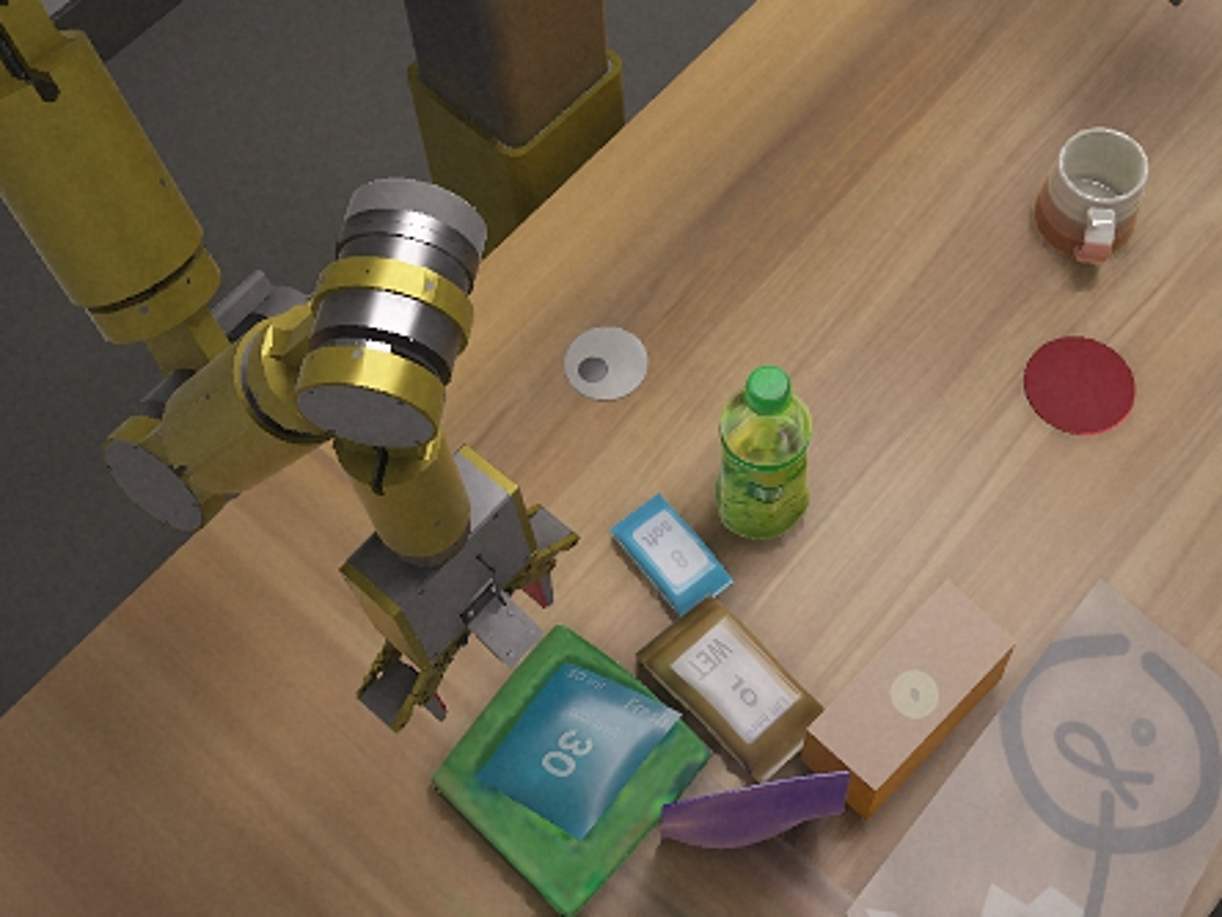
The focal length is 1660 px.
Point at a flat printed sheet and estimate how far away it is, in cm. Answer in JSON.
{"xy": [1107, 816], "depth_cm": 116.1}
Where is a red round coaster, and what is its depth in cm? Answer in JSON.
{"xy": [1072, 386], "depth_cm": 131.9}
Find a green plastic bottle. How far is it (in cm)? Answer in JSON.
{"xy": [772, 499], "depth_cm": 119.5}
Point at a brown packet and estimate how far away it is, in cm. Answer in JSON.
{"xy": [763, 720], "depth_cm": 116.7}
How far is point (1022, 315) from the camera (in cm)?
135.4
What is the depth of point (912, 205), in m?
1.406
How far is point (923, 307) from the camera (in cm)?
135.9
